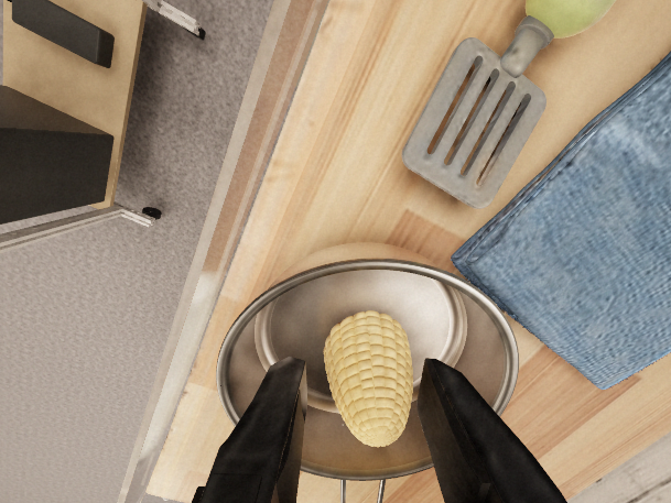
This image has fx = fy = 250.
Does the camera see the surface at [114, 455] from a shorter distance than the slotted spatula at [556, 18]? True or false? false
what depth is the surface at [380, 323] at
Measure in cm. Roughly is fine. 10cm
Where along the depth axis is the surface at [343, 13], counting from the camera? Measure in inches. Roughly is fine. 3in
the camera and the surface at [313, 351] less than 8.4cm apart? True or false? false
